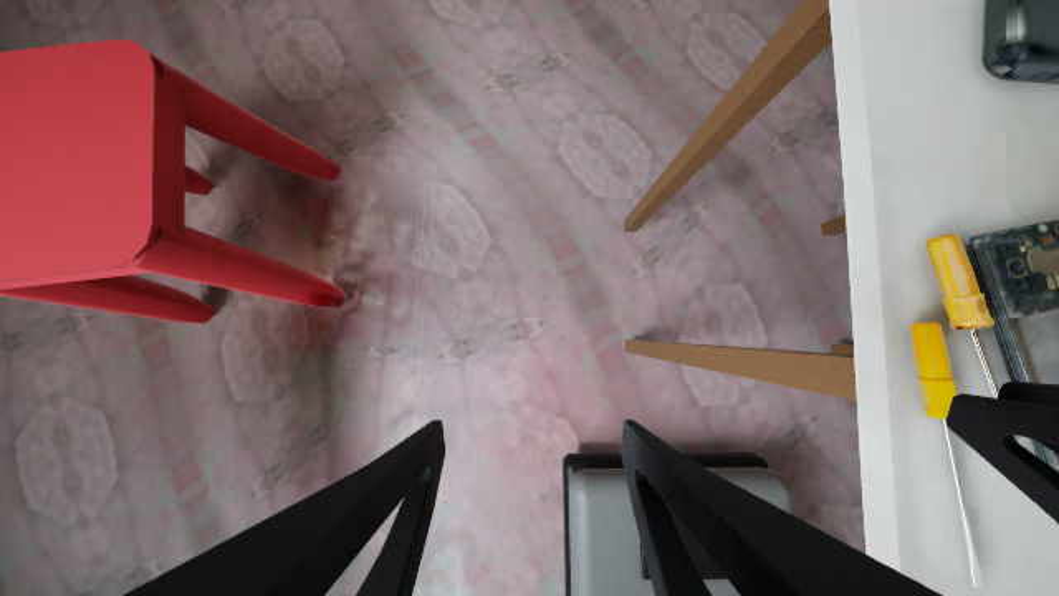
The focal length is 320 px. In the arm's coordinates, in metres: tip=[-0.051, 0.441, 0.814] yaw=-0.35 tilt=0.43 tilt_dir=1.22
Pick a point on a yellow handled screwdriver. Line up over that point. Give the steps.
Yellow handled screwdriver: at (948, 269)
Where the gripper would land: (532, 345)
Offset right in the image ≈ 0.233 m
Offset up in the image ≈ 0.070 m
Image right, in the arm's axes = (cos(yaw), sin(yaw)) = (cos(-0.35), sin(-0.35)) = (0.939, -0.343)
Image up, in the arm's axes = (-sin(yaw), cos(yaw)) = (0.343, 0.939)
Move = offset right × image right + offset up × image up = 0.233 × (0.939, -0.343) + 0.070 × (0.343, 0.939) = (0.243, -0.014) m
Target = tip + move = (-0.051, 0.441) + (0.243, -0.014) = (0.192, 0.427) m
Distance to move = √(0.243² + (-0.014)²) = 0.243 m
Already lined up (within 0.02 m)? 0.243 ≥ 0.02, so no
